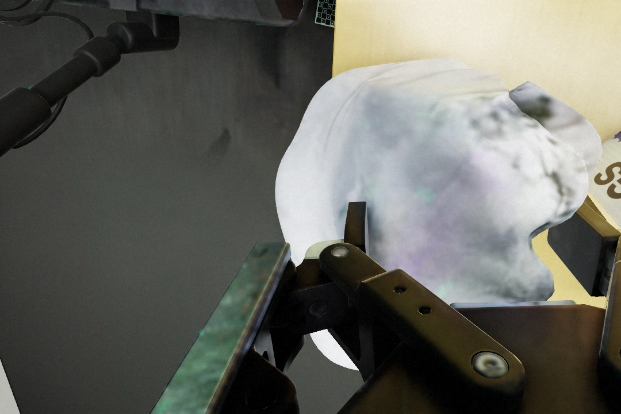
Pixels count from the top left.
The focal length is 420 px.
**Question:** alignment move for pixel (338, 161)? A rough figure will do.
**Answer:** 5 cm to the left, then 1 cm up

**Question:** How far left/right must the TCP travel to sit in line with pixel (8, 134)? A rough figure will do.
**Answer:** 26 cm to the left

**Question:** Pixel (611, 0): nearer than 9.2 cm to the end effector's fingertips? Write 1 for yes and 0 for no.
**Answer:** 0

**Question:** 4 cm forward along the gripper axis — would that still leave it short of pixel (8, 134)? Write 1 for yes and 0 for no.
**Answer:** 1

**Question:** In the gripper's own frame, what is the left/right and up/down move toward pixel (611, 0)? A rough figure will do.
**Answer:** 13 cm to the right, then 9 cm up

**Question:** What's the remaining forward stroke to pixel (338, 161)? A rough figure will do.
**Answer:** roughly 4 cm

